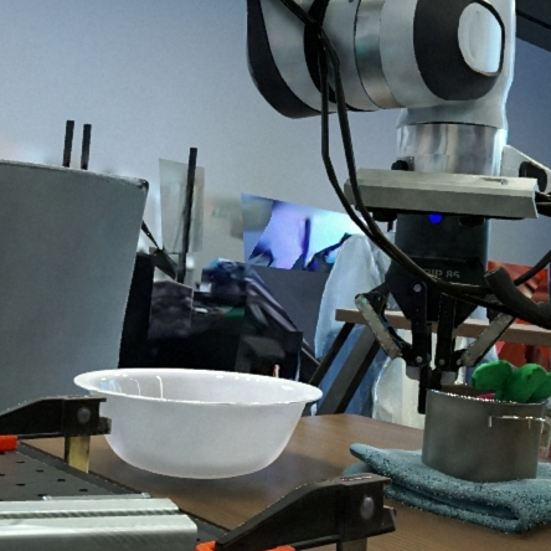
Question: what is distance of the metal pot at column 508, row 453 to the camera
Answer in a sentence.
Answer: The metal pot at column 508, row 453 has a depth from the camera of 27.3 inches.

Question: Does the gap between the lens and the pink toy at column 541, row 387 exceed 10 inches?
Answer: Yep.

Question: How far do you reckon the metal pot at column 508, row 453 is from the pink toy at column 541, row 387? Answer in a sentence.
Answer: Measured point to point, the metal pot at column 508, row 453 and the pink toy at column 541, row 387 are 2.3 inches apart.

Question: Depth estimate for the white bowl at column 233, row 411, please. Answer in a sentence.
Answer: From where the picture was taken, the white bowl at column 233, row 411 is about 27.3 inches away.

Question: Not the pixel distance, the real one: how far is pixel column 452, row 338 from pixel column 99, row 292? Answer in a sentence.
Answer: A straight line from pixel column 452, row 338 to pixel column 99, row 292 would be 30.1 inches long.

